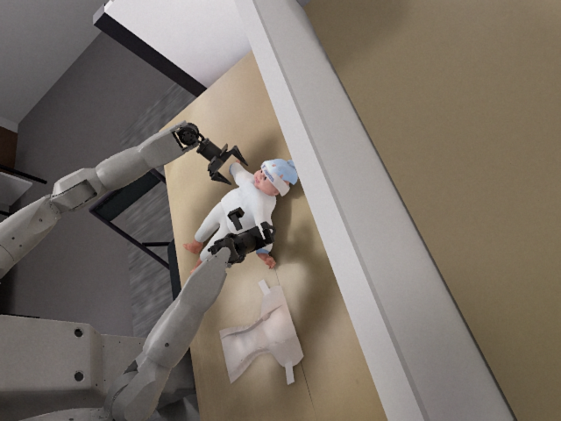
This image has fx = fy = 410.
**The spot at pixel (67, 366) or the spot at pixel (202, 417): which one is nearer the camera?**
The spot at pixel (67, 366).

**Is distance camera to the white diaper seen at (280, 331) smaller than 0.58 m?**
Nope.

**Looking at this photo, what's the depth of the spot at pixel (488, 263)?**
0.94 m.

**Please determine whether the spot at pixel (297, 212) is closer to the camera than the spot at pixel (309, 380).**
Nope.

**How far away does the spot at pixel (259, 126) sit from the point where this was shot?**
1.54 m.

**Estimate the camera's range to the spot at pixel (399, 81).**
1.24 m.

